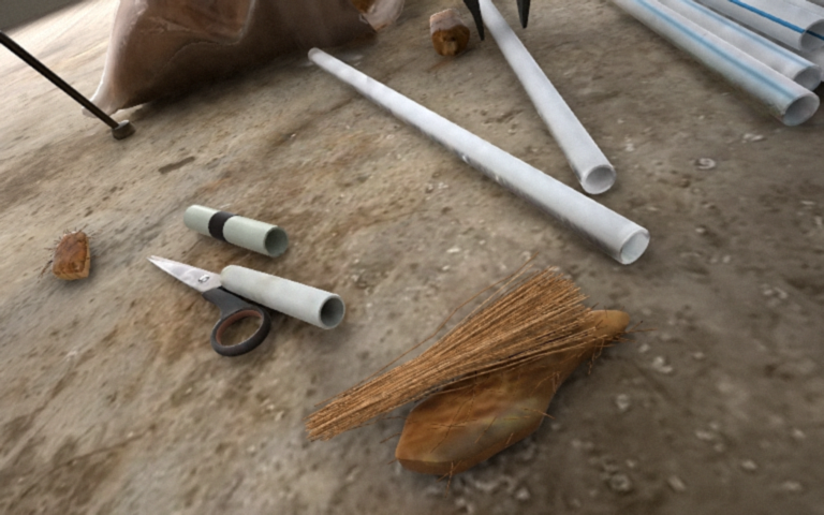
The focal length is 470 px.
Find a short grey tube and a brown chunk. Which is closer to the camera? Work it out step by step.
Short grey tube: at (220, 225), depth ≈ 28.7 cm
Brown chunk: at (446, 24), depth ≈ 43.1 cm
Compare the depths: 28.7 < 43.1
Answer: short grey tube
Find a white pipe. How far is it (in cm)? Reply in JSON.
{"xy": [572, 144], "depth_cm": 24.8}
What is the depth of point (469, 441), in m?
0.15
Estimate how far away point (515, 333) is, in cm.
16.0
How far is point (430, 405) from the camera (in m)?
0.16
